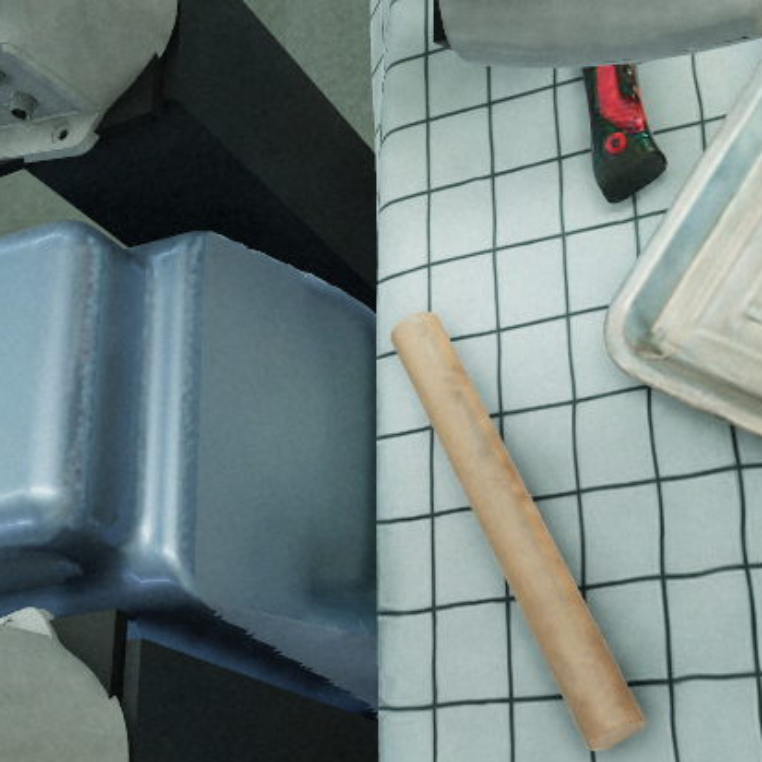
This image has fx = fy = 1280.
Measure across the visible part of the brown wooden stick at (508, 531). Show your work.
Physical size ≈ 2.8 cm
Endpoints: (487, 542), (540, 515)
Apparent size = √((540 - 487)² + (542 - 515)²) = 59 px
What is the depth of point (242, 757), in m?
0.761
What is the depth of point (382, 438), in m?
0.666
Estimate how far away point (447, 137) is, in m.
0.716
